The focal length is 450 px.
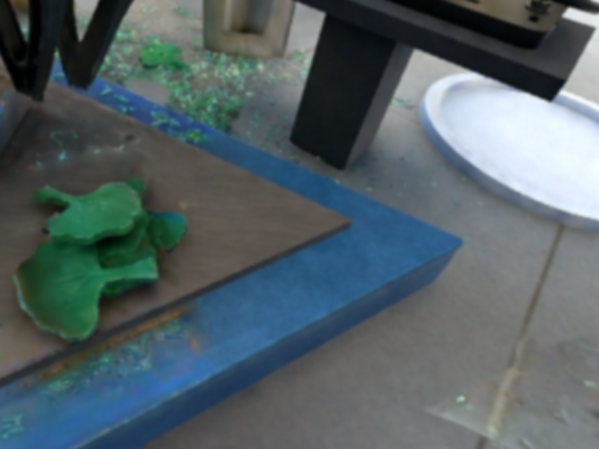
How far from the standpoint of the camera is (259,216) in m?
0.245

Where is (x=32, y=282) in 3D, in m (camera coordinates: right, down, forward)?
(-0.112, 0.025, 0.170)

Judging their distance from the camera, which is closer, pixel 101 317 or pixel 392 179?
pixel 101 317

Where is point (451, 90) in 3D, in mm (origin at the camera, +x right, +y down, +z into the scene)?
(145, -138, 489)

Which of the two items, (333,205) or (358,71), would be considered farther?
(358,71)

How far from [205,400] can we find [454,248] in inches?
6.33

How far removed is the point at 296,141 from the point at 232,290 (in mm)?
183

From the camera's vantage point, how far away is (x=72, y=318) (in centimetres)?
16.6

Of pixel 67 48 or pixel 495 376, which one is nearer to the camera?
pixel 67 48

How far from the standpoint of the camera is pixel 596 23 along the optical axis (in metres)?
0.743

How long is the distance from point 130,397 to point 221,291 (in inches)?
2.47

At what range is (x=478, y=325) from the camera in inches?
11.80

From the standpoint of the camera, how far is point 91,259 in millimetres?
184

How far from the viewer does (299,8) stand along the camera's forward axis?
576 millimetres

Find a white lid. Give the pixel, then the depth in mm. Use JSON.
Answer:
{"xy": [494, 147], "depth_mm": 437}

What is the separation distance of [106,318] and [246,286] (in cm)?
6.9

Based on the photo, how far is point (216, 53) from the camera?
0.451 m

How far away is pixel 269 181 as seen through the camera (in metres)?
0.266
